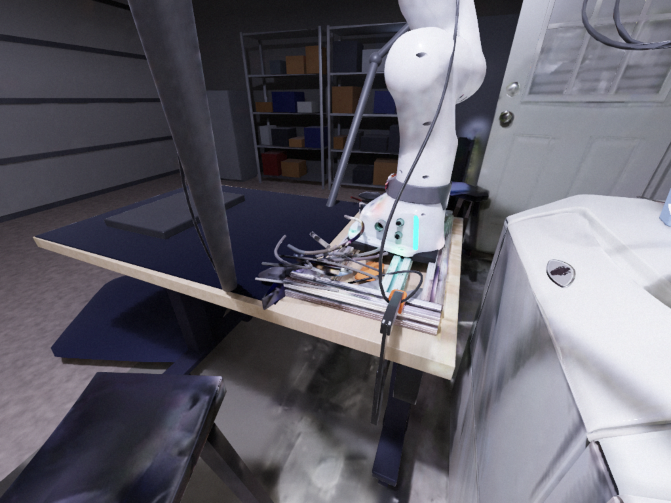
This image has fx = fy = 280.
Q1. What is the distance between the camera and pixel (391, 411)?
[A] 91 centimeters [B] 144 centimeters
A1. A

Q2. Distance of pixel (56, 234) relative to pixel (197, 238)?
[A] 40 centimeters [B] 87 centimeters
A2. A

Q3. Tell me the distance from the viewpoint to pixel (451, 80).
[A] 15 centimeters [B] 26 centimeters [C] 43 centimeters [D] 73 centimeters
A3. C

Q4. Which is at a greater distance from the camera, pixel (549, 162) or pixel (197, 238)?
[A] pixel (197, 238) [B] pixel (549, 162)
A4. B

